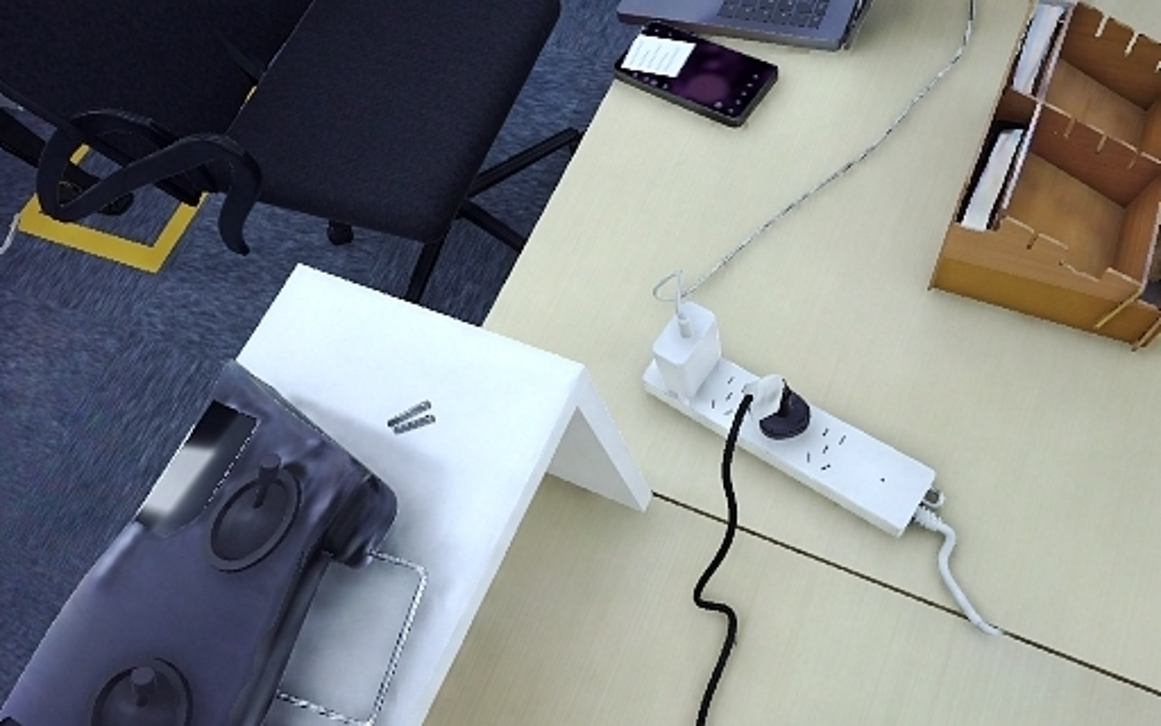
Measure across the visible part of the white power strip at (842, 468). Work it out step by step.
Physical size ≈ 5.6 cm
Edges: (827, 497), (863, 431)
Size in pixels = √((863 − 827)² + (497 − 431)²) = 75 px
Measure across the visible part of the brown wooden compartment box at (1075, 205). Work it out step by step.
Physical size ≈ 22.9 cm
Edges: (1041, 319), (1129, 26)
Size in pixels = √((1129 − 1041)² + (319 − 26)²) = 306 px
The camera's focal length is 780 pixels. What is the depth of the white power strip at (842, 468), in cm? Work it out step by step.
Distance from the camera = focal length × physical size / size in pixels = 780 × 5.6 / 75 = 58.2 cm
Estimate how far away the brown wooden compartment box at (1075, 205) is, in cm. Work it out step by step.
Distance from the camera = focal length × physical size / size in pixels = 780 × 22.9 / 306 = 58.4 cm
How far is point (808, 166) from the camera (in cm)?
71.4
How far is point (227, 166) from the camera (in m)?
1.29
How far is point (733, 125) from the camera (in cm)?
74.6
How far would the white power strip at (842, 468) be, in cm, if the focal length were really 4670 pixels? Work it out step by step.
Distance from the camera = focal length × physical size / size in pixels = 4670 × 5.6 / 75 = 348.7 cm
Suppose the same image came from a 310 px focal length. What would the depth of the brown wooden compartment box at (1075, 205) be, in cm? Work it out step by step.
Distance from the camera = focal length × physical size / size in pixels = 310 × 22.9 / 306 = 23.2 cm
